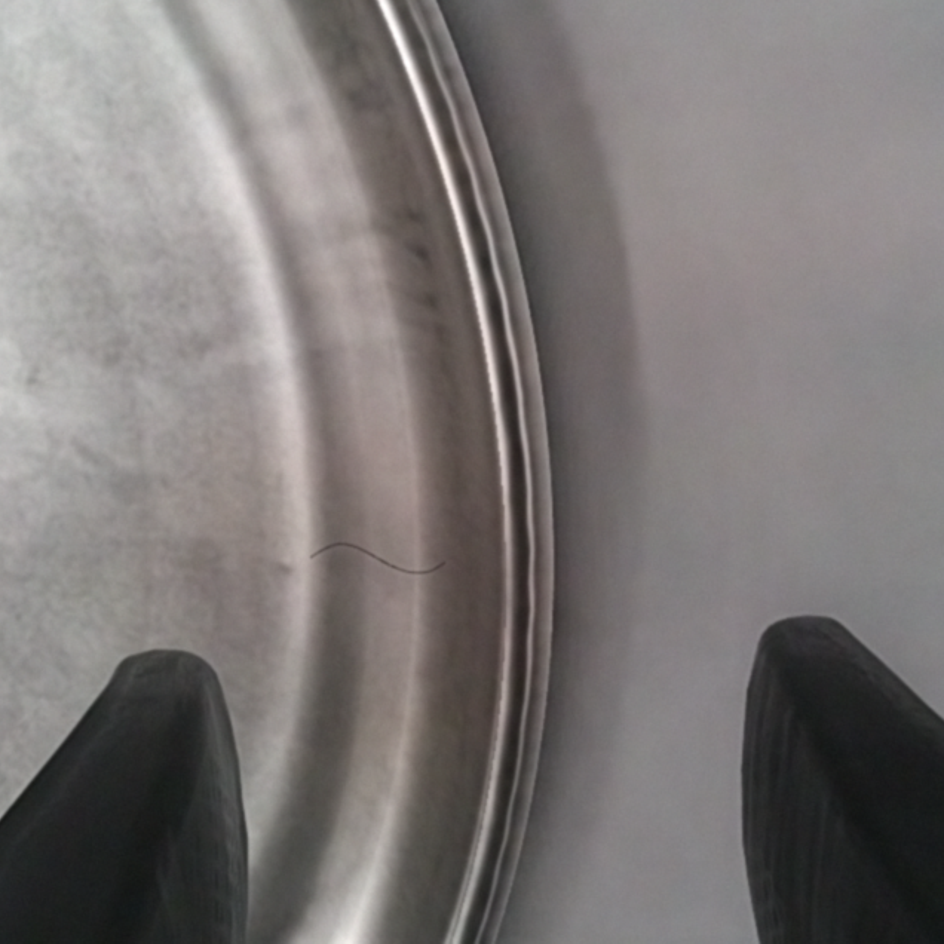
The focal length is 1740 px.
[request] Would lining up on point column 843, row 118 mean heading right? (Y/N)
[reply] Y
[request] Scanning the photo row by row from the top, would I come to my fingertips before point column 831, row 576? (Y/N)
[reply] N
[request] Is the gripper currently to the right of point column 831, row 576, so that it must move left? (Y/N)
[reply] N
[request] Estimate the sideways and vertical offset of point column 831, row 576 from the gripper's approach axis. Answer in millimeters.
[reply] right: 36, down: 15
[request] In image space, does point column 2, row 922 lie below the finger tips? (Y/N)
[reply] Y
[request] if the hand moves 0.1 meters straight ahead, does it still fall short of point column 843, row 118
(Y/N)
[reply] N
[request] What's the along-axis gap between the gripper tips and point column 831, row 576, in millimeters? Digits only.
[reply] 49
